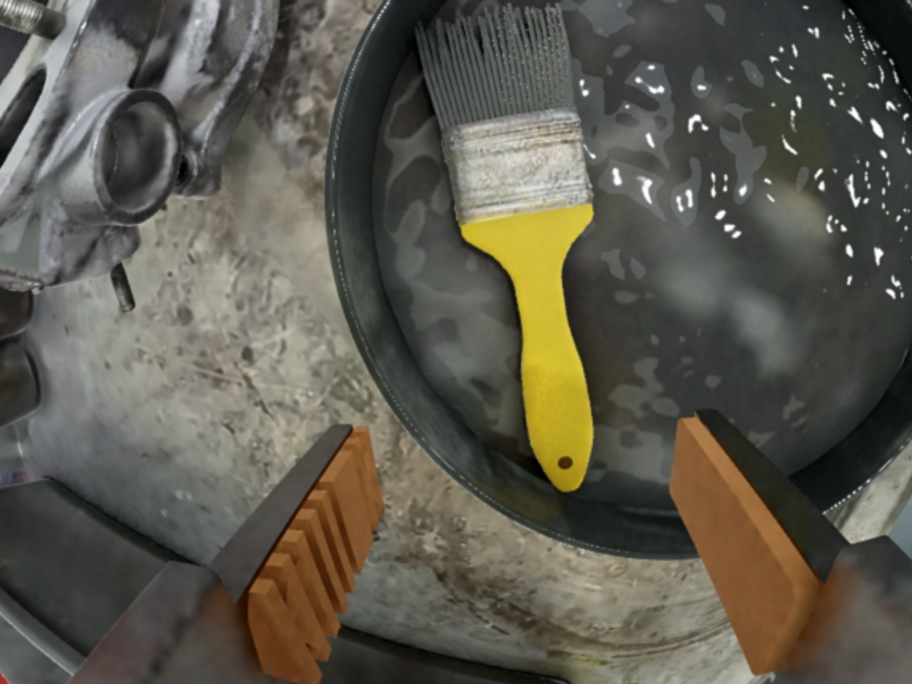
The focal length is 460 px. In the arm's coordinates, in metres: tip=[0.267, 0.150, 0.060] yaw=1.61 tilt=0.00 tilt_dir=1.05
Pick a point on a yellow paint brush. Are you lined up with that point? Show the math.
Yellow paint brush: pixel (508, 216)
Going straight down, the gripper lands at: (519, 317)
Offset right in the image ≈ -0.002 m
Offset up in the image ≈ 0.037 m
Image right, in the arm's axes = (cos(yaw), sin(yaw)) = (cos(1.61), sin(1.61)) = (-0.039, 0.999)
Image up, in the arm's axes = (-sin(yaw), cos(yaw)) = (-0.999, -0.039)
Move = offset right × image right + offset up × image up = -0.002 × (-0.039, 0.999) + 0.037 × (-0.999, -0.039) = (-0.037, -0.003) m
Target = tip + move = (0.267, 0.150) + (-0.037, -0.003) = (0.230, 0.147) m
Distance to move = √((-0.037)² + (-0.003)²) = 0.037 m
Lined up (within 0.02 m)? 0.037 ≥ 0.02, so no
